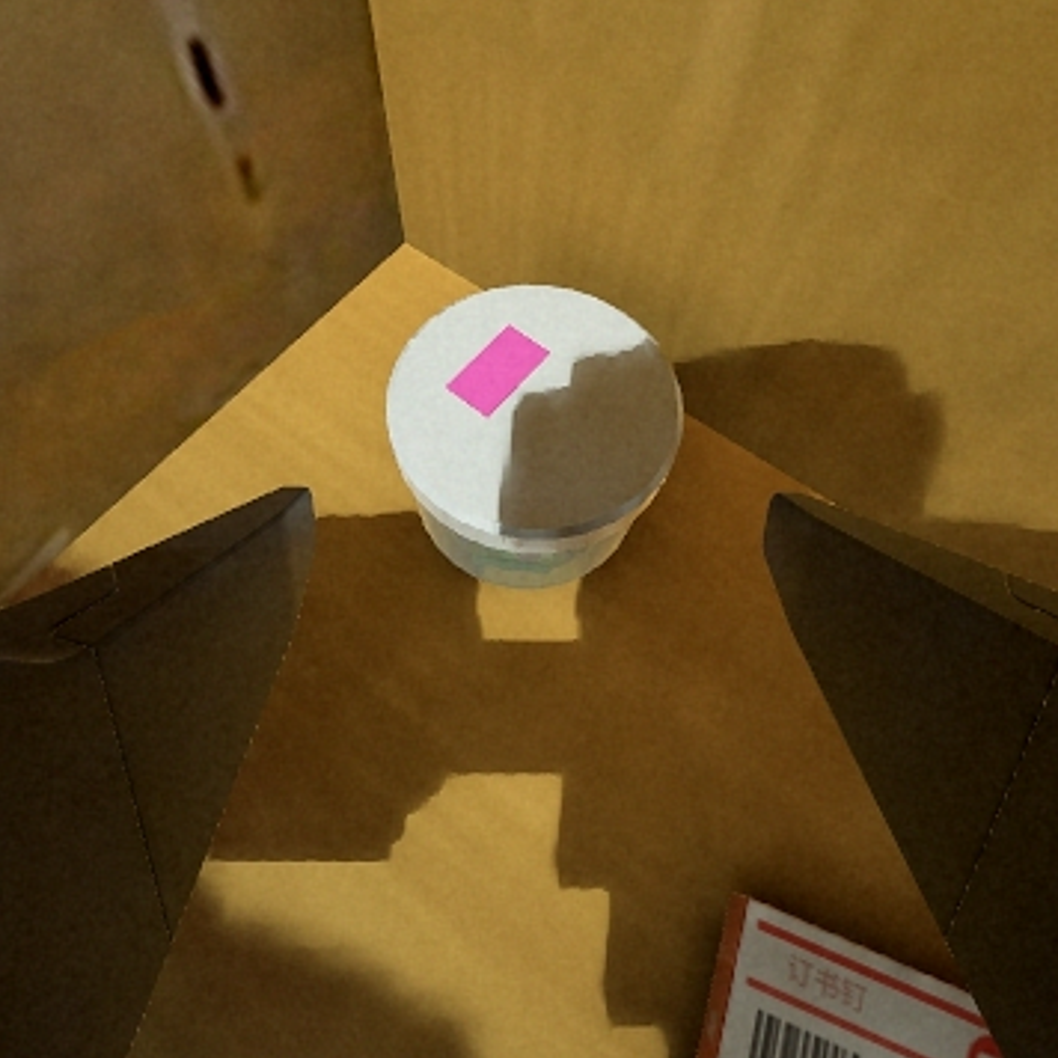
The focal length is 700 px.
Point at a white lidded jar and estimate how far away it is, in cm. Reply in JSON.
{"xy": [506, 459], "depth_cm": 13.1}
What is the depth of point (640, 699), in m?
0.15
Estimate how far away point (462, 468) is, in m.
0.13
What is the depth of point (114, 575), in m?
0.07
